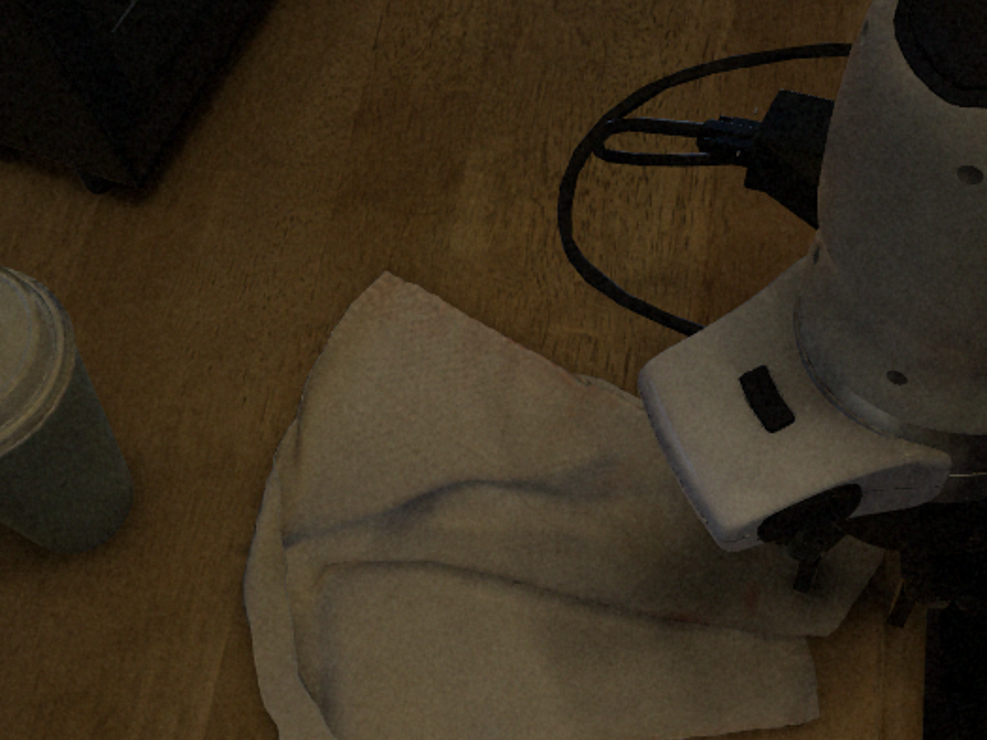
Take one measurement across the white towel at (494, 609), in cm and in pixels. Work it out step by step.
Physical size ≈ 23.8 cm
Edges: (263, 491), (736, 732)
Size in pixels = √((736 - 263)² + (732 - 491)²) = 531 px
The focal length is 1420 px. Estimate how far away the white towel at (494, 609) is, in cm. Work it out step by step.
Depth = focal length · physical size / size in pixels = 1420 · 23.8 / 531 = 63.6 cm
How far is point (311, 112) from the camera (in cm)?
76.8
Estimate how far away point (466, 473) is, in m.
0.655
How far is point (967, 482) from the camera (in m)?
0.410
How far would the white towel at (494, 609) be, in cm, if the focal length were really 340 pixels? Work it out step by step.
Depth = focal length · physical size / size in pixels = 340 · 23.8 / 531 = 15.2 cm
